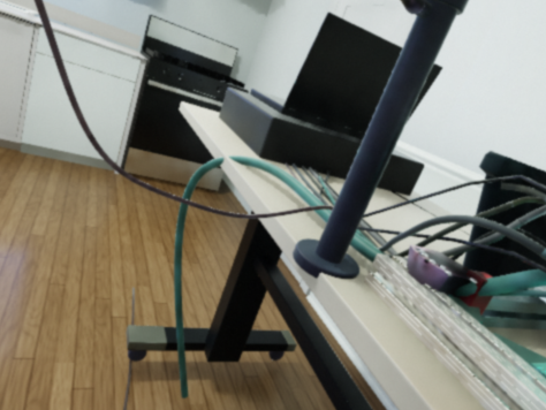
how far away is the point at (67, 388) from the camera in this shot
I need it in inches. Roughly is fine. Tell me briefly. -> Somewhere near 47 inches.
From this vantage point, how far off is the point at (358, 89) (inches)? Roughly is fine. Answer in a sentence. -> The camera is 37 inches from the point at (358, 89).
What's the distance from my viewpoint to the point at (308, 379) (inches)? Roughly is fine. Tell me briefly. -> About 63 inches.
